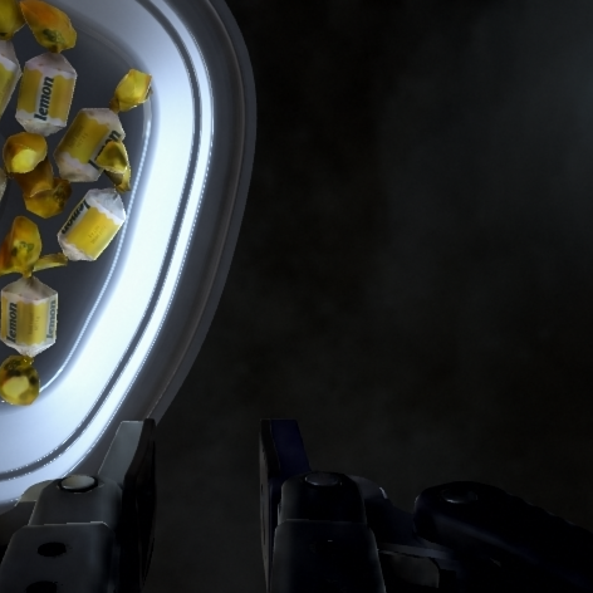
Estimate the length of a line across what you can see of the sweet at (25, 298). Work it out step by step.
Physical size ~ 5.9 cm
Edges: (25, 217), (25, 405)
Apparent size = 405 - 217 = 188 px
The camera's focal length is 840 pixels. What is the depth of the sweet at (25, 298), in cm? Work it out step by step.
Depth = focal length * physical size / apparent size = 840 * 5.9 / 188 = 26.4 cm
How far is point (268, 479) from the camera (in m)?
0.134
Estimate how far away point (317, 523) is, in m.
0.100
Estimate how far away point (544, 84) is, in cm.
28.6
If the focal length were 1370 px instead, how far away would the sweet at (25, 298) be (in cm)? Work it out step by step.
Depth = focal length * physical size / apparent size = 1370 * 5.9 / 188 = 43.0 cm
